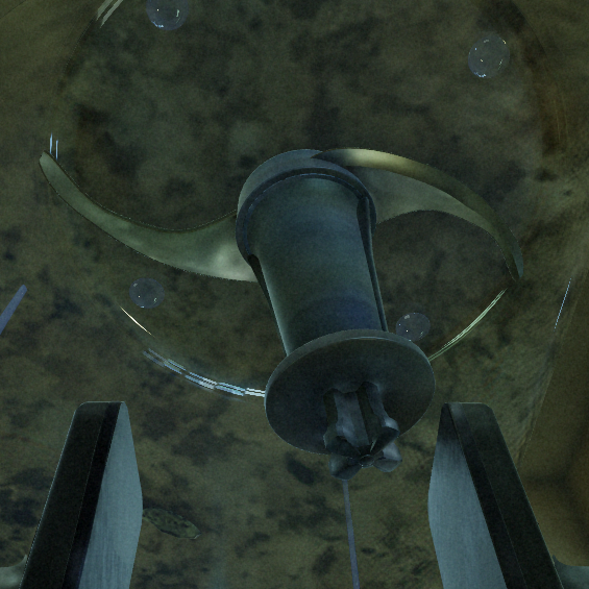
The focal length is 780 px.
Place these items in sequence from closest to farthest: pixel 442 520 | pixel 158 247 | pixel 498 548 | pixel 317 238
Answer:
pixel 498 548
pixel 442 520
pixel 317 238
pixel 158 247

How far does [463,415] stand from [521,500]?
0.052 ft

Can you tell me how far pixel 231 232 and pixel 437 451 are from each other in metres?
0.072

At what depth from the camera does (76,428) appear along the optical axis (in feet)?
0.319

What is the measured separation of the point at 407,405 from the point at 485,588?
0.044 meters

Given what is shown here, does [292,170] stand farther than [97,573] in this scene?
Yes

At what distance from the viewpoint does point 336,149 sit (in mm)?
154

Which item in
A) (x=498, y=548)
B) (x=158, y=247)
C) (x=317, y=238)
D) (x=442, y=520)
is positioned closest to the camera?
(x=498, y=548)

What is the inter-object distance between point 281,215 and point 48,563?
0.279 feet

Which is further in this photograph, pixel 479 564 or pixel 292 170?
pixel 292 170

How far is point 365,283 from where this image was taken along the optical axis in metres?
0.137

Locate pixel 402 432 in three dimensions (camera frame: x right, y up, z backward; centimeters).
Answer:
(1.8, -2.3, -13.2)

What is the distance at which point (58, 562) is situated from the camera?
0.259 feet

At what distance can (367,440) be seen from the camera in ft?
0.378

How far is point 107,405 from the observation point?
0.334ft

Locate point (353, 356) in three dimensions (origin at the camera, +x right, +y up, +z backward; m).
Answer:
(0.009, -0.009, -0.118)

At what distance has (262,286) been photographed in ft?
0.503

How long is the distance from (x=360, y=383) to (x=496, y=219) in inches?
2.55

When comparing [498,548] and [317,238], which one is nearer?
[498,548]

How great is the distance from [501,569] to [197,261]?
10.2 cm

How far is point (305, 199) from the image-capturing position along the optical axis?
0.150 meters

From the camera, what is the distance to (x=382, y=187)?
16.0 cm

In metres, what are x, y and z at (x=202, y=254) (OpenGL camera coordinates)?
(-0.019, 0.008, -0.165)
